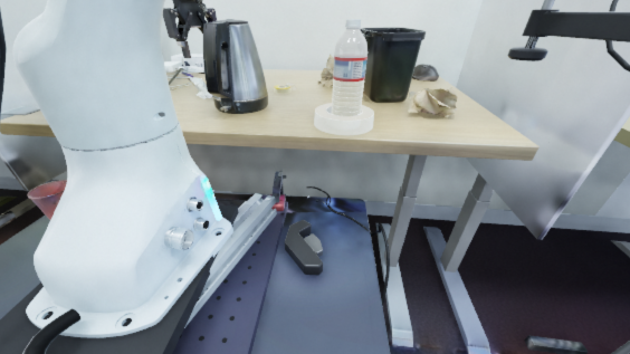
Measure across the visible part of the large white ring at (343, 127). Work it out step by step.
True size: about 12.3 cm
Edges: (313, 117), (372, 121)
Size in pixels = sqrt((372 - 313)^2 + (121 - 117)^2) = 59 px
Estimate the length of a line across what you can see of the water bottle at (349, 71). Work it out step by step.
True size: about 6.2 cm
Edges: (332, 70), (365, 72)
Size in pixels = sqrt((365 - 332)^2 + (72 - 70)^2) = 33 px
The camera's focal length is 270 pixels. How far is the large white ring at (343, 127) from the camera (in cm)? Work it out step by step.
Distance = focal length * true size / size in pixels = 270 * 12.3 / 59 = 56.3 cm
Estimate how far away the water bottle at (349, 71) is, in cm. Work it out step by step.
Distance = focal length * true size / size in pixels = 270 * 6.2 / 33 = 50.7 cm
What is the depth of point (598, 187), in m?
1.39
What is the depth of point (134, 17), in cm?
21.1
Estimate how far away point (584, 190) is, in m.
1.41
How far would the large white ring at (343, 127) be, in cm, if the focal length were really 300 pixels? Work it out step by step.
Distance = focal length * true size / size in pixels = 300 * 12.3 / 59 = 62.5 cm
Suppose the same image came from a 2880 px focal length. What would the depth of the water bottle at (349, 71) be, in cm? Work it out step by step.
Distance = focal length * true size / size in pixels = 2880 * 6.2 / 33 = 541.1 cm
